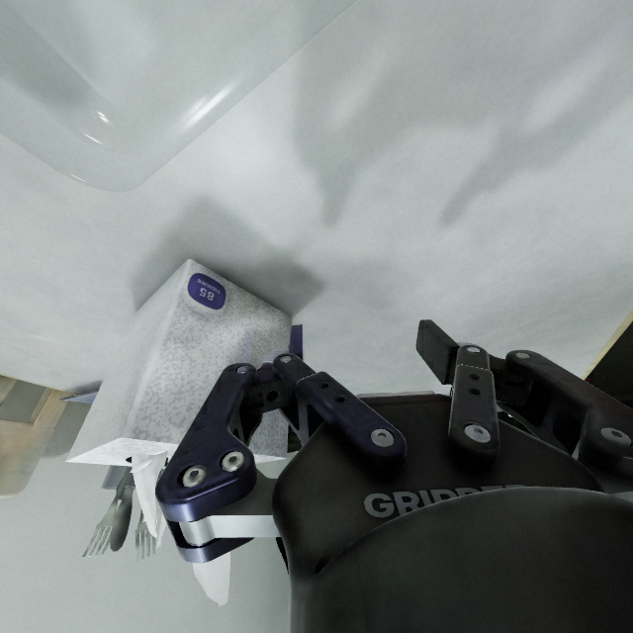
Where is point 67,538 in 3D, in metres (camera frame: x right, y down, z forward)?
(-0.469, 0.419, 0.504)

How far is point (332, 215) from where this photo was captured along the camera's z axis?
0.180 m

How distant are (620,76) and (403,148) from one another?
9.8cm

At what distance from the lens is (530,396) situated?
0.396 feet

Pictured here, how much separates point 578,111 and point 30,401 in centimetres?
81.8

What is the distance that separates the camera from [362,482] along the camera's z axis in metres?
0.067

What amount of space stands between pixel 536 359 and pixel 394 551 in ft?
0.364

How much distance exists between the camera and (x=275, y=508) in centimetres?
6.5

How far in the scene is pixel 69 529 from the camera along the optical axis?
1.673ft

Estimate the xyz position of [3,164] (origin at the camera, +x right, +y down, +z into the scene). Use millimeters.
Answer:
(-175, -85, 149)

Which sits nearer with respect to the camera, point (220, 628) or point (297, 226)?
point (297, 226)

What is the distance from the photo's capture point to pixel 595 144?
14.8 centimetres

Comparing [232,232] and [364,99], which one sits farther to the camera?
[232,232]

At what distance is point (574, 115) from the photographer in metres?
0.136

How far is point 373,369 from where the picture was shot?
38.9cm

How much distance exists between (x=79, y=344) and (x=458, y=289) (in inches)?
16.39

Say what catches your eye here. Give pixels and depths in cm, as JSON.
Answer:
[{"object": "fork", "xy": [109, 522], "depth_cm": 33.9}]
